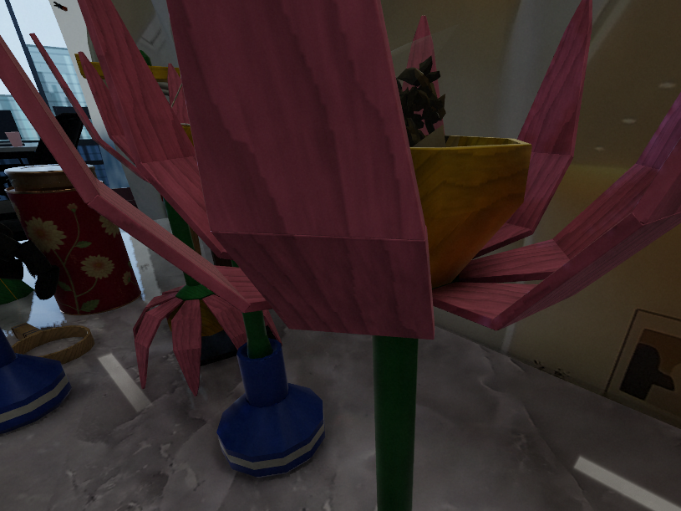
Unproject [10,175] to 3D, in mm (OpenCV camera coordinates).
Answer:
(-387, -85, 545)

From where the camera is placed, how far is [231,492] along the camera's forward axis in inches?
10.82

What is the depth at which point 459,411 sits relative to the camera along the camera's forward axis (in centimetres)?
32.8

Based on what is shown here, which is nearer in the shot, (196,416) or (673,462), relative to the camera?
(673,462)

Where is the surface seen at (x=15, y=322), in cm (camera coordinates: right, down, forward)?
(-43.5, 10.4, 58.6)

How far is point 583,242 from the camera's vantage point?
0.079 metres

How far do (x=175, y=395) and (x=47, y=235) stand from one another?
0.305 metres

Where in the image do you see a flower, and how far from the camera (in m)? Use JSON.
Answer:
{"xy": [320, 150], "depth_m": 0.033}

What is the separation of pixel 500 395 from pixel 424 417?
87 millimetres

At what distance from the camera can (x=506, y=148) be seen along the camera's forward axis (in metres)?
0.067

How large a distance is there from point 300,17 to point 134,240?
3.407ft

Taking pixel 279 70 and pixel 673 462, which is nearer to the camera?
pixel 279 70

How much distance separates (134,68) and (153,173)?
0.025 meters

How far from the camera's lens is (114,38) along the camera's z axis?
0.329ft

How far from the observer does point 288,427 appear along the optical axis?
0.282m

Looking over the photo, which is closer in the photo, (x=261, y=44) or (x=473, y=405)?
(x=261, y=44)

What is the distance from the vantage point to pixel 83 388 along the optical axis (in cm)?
42.1

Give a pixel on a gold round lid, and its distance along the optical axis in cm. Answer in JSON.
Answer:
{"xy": [15, 177], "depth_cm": 54.4}

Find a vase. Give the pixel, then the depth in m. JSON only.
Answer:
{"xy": [287, 435], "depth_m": 0.279}

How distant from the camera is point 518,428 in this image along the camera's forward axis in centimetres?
29.8
